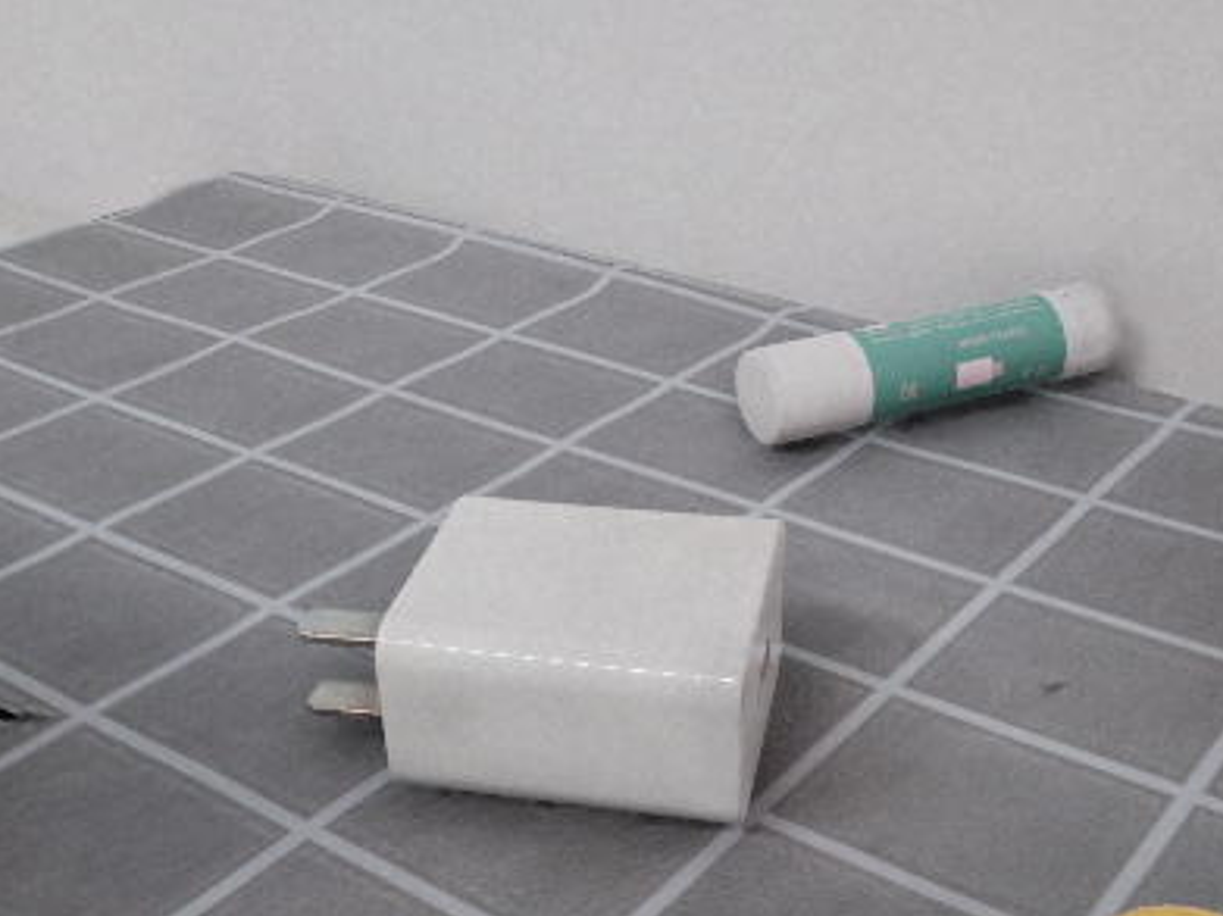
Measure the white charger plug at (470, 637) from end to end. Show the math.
Physical span ~ 6.8 cm
Edges: (304, 617), (778, 674)
Span in the image = sqrt((778 - 304)**2 + (674 - 617)**2) = 477 px
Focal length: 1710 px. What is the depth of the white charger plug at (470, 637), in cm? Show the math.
Distance from the camera = focal length * physical span / span in the image = 1710 * 6.8 / 477 = 24.4 cm
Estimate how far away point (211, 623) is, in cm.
28.3
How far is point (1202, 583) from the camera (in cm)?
29.4
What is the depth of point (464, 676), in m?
0.225
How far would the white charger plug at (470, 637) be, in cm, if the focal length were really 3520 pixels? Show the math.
Distance from the camera = focal length * physical span / span in the image = 3520 * 6.8 / 477 = 50.2 cm
